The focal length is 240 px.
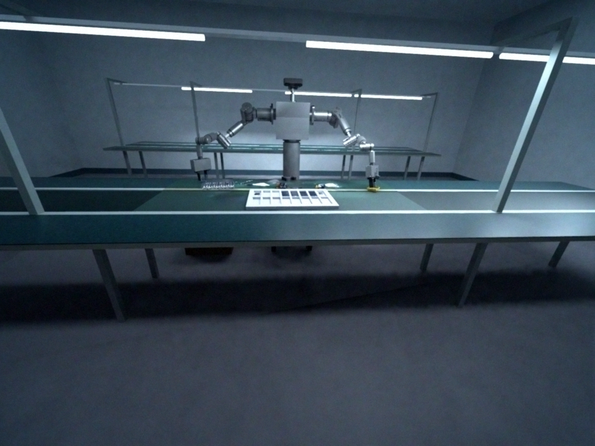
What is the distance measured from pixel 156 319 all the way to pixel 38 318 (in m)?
0.74

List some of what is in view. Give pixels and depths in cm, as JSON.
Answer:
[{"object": "white tray", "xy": [308, 202], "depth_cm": 149.1}]

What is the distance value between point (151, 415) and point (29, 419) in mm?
509

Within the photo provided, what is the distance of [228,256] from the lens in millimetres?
2260

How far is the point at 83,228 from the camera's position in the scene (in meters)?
1.07

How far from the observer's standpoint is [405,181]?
2.10 meters

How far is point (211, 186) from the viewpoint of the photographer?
5.707 feet

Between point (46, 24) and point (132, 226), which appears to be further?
point (46, 24)

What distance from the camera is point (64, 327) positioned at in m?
1.47

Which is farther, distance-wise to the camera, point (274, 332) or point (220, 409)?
point (274, 332)

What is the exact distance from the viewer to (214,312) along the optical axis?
161.1 cm

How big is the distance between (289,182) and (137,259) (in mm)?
1557

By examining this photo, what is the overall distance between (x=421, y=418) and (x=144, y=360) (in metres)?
1.41

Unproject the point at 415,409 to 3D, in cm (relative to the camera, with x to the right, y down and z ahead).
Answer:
(55.1, 86.8, 111.0)

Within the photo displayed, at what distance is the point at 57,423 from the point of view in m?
1.02

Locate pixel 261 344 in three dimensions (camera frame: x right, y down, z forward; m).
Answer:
(-0.215, 0.713, 1.403)

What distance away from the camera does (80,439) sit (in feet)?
3.19

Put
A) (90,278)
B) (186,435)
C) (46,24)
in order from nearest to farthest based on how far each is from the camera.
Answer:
1. (186,435)
2. (46,24)
3. (90,278)
